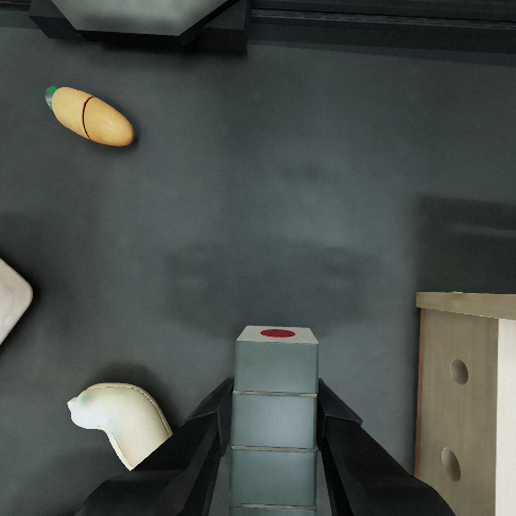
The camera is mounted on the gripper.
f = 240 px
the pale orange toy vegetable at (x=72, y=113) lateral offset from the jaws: Left by 15.7 centimetres.
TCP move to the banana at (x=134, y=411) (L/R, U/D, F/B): Left by 9.5 centimetres, down by 3.6 centimetres and forward by 1.9 centimetres.
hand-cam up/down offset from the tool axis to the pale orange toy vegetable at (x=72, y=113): Up by 17.1 centimetres.
